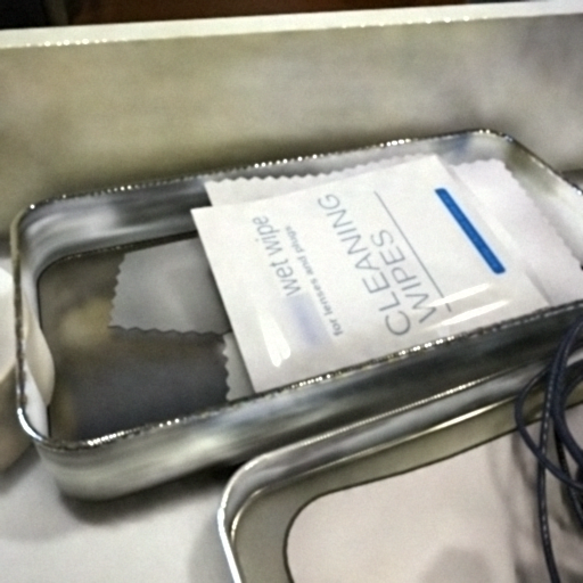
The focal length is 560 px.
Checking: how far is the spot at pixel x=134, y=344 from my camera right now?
14.1 centimetres.

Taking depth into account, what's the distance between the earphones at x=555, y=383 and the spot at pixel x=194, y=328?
8.5 centimetres.

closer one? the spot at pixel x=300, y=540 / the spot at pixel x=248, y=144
The spot at pixel x=300, y=540.

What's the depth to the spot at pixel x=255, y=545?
10.6 centimetres.

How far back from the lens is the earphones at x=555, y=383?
12.2 centimetres.

